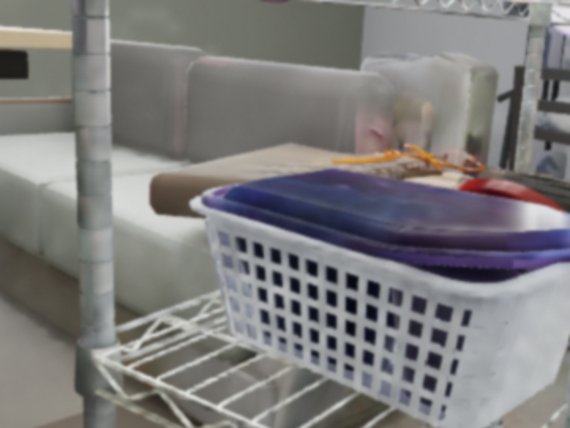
Operator: Roughly how far is the large blue lid seen at <305, 210> from the white basket seen at <523, 357> in the actual scene?
Robot: 175 millimetres
Operator: Roughly how far is the spot at pixel <116, 367> from the spot at pixel <507, 310> in the actual scene?
Robot: 293 millimetres
Operator: Roughly how far is the spot at pixel <422, 237> from the spot at pixel <26, 234> in the actual scene?
Robot: 2007 millimetres
Operator: Roughly how far is the spot at pixel <414, 210> from the spot at pixel <417, 382> in the actual scene?
Robot: 120 millimetres
Operator: 200 millimetres — is the white basket seen at <523, 357> closer than that to the camera? (Y/N)
Robot: N
Operator: Camera distance of the spot at pixel <422, 237>?
Robot: 479 millimetres
Operator: From this vantage point, how far off is the large blue lid seen at <305, 210>?
Robot: 537 millimetres
